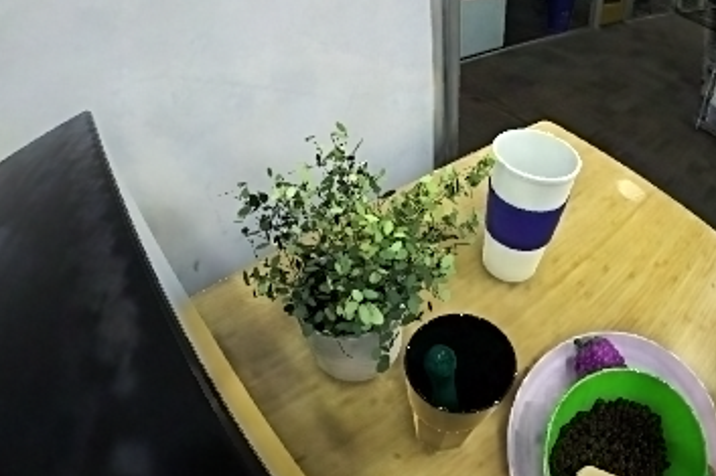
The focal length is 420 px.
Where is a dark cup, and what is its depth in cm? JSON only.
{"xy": [477, 349], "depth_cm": 31.4}
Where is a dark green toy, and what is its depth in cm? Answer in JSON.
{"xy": [439, 375], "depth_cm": 30.3}
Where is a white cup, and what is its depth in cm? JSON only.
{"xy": [518, 244], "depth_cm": 41.4}
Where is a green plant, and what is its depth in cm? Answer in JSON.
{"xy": [341, 308], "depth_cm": 26.3}
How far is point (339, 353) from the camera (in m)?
0.357
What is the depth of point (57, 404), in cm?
9.7
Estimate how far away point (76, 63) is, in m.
0.301
